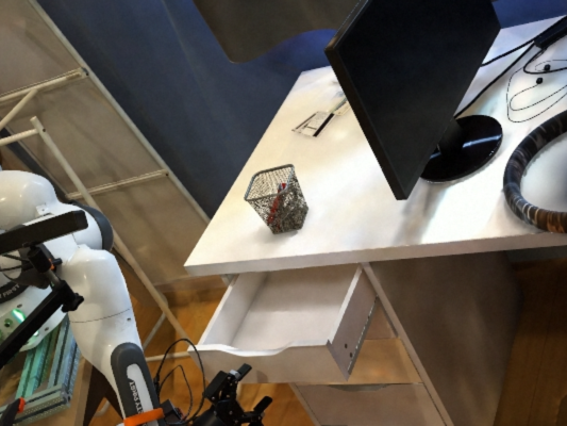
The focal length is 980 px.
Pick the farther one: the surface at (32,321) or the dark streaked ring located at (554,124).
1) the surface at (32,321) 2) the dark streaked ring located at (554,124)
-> 2
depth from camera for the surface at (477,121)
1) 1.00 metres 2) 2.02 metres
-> 2
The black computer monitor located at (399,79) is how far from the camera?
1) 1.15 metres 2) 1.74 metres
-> 2
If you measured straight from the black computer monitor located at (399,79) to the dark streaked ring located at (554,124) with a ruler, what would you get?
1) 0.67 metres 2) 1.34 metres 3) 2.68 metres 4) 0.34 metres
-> 4
